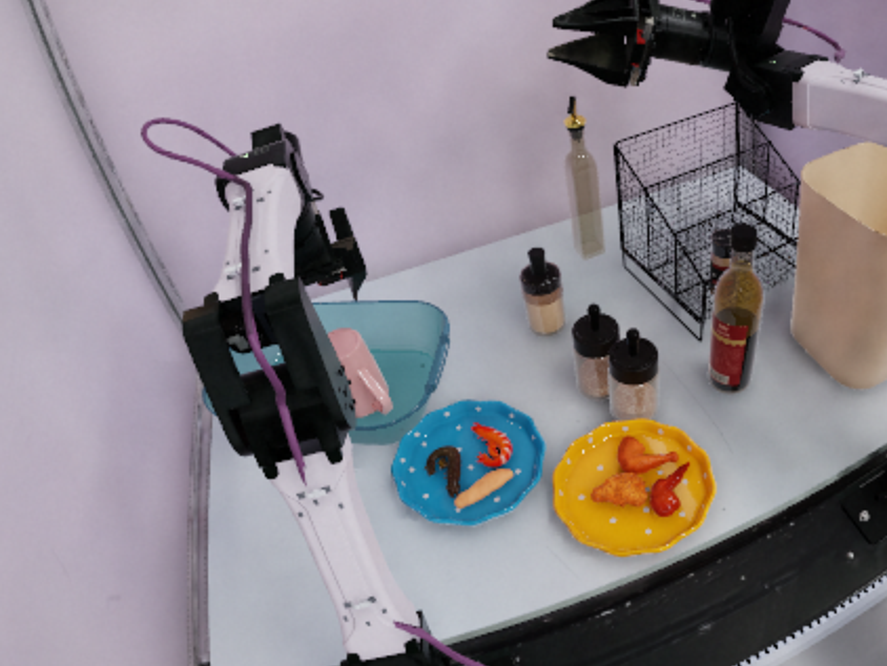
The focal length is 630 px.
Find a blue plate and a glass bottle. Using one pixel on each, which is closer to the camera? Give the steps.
Blue plate: at (410, 484), depth ~ 76.3 cm
Glass bottle: at (585, 202), depth ~ 101.8 cm
Compare the depths: 76.3 < 101.8
Closer: blue plate
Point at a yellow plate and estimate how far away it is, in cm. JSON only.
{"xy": [581, 467], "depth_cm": 73.2}
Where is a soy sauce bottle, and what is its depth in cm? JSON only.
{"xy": [743, 299], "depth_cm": 68.4}
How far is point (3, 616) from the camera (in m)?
0.378
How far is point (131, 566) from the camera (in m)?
0.630
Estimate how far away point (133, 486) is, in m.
0.721
